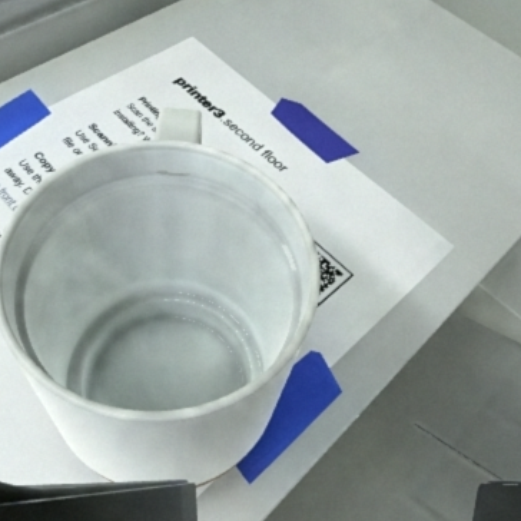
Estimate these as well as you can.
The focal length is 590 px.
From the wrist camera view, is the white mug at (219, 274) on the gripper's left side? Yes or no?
yes

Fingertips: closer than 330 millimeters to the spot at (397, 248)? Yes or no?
yes

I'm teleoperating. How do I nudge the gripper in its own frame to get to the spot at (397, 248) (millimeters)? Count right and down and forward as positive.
62, 42, 221

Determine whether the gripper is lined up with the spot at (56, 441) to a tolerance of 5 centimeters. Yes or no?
no

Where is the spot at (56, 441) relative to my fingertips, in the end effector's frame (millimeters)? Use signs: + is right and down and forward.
-95, 89, 124

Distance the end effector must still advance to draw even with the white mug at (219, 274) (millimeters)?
142

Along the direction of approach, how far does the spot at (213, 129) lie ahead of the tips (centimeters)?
27.5

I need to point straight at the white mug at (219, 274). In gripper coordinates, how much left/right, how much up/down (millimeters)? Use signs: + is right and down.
-28, 22

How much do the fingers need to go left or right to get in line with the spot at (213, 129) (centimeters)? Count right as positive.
-3.9

